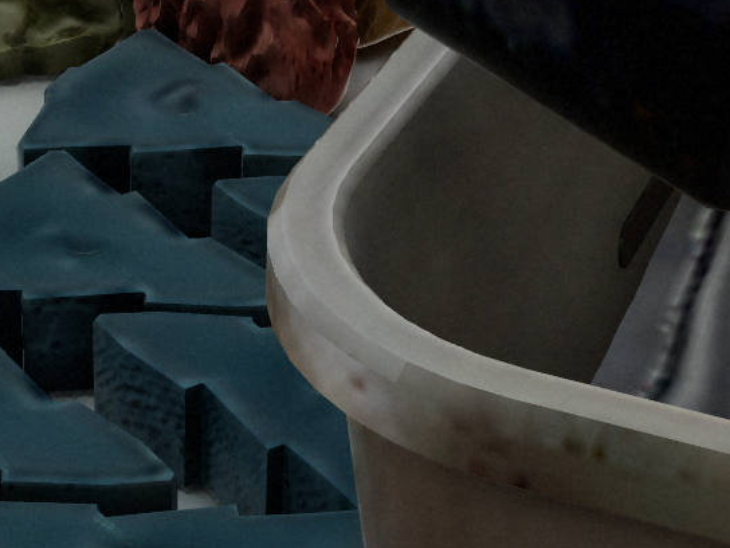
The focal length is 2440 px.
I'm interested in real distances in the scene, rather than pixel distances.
Input: Tell me the distance between the point at 248,220 and the point at 360,414.
Output: approx. 5.0 in
Input: Tell me the distance between the point at 468,210 and the point at 240,415.
Output: approx. 1.9 in
Input: Tell me the distance between the point at 306,251 and the point at 577,96.
Output: approx. 1.0 in
Input: Tell me the distance from the viewpoint to the point at 577,96.
Output: approx. 7.5 in
Input: Estimate depth: the point at 240,415.
Output: approx. 10.9 in
Input: What's the depth to the point at 306,251?
Output: approx. 7.9 in
